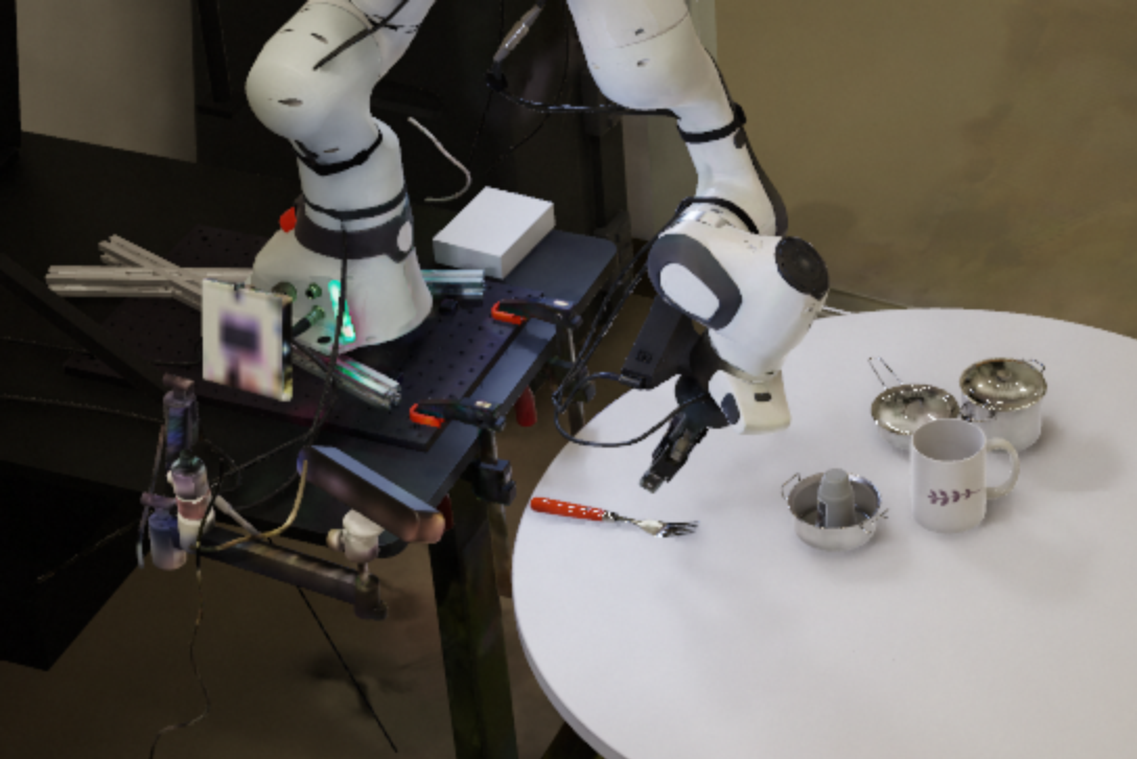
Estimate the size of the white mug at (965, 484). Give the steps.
Physical size ≈ 11.9 cm
Endpoints: (965, 420), (965, 530)
Size in pixels = 530 - 420 = 110 px
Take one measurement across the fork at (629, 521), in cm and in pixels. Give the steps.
Physical size ≈ 19.0 cm
Endpoints: (531, 506), (695, 531)
Size in pixels = √((695 - 531)² + (531 - 506)²) = 166 px
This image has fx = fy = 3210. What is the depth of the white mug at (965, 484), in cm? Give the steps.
Distance from the camera = focal length × physical size / size in pixels = 3210 × 11.9 / 110 = 347.3 cm
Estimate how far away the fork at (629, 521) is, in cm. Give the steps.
Distance from the camera = focal length × physical size / size in pixels = 3210 × 19.0 / 166 = 367.4 cm
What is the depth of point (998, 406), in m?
3.542
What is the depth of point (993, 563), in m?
3.440
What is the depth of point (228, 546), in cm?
290.3
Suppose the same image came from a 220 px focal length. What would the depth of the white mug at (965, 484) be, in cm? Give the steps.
Distance from the camera = focal length × physical size / size in pixels = 220 × 11.9 / 110 = 23.8 cm
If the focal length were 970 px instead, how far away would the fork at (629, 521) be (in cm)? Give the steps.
Distance from the camera = focal length × physical size / size in pixels = 970 × 19.0 / 166 = 111.0 cm
